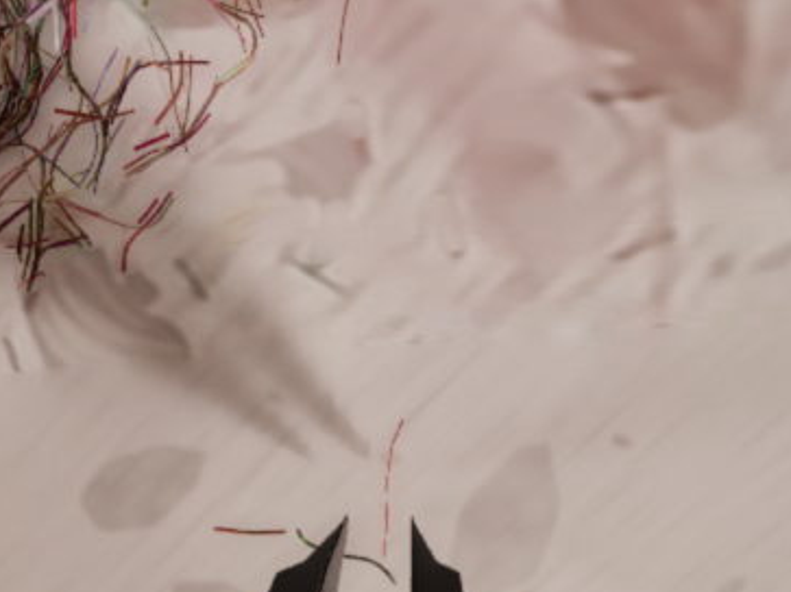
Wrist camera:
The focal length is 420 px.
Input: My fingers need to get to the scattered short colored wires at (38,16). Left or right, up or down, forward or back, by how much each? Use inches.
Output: 4.1 left, then 6.2 up, then 0.5 forward
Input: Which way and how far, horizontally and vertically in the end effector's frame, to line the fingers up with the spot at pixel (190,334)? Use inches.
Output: 2.6 left, then 2.3 up
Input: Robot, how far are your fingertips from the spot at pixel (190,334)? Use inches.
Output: 3.5
